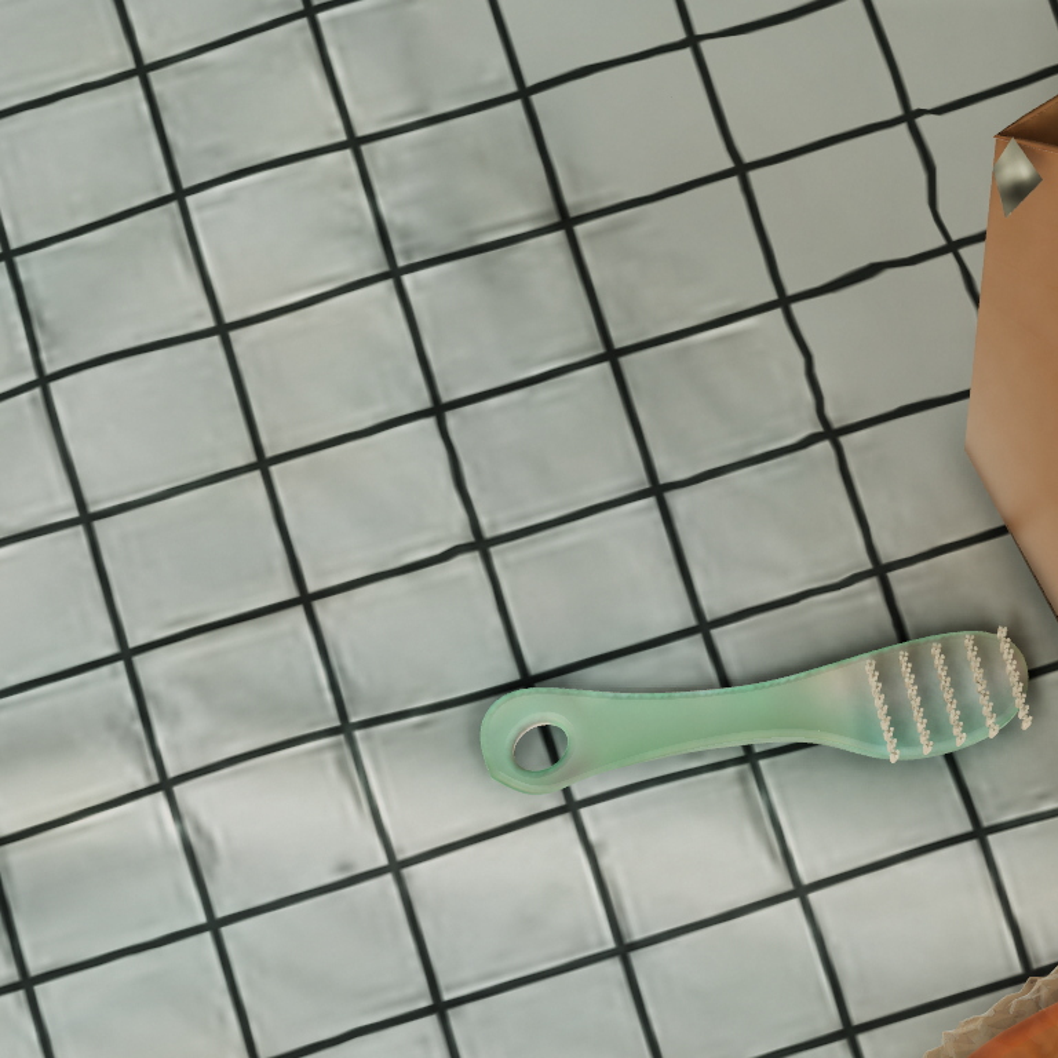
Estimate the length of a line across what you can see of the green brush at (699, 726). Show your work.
Physical span ≈ 14.2 cm
Edge pixels: (483, 755), (1027, 683)
Span in pixels = √((1027 − 483)² + (755 − 683)²) = 549 px
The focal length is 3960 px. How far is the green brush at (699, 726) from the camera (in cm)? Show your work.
Distance = focal length × physical span ÷ span in pixels = 3960 × 14.2 ÷ 549 = 102.4 cm
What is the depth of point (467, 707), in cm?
103.4
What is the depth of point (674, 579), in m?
1.042
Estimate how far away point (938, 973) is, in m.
1.017
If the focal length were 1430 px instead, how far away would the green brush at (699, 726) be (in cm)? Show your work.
Distance = focal length × physical span ÷ span in pixels = 1430 × 14.2 ÷ 549 = 37.0 cm
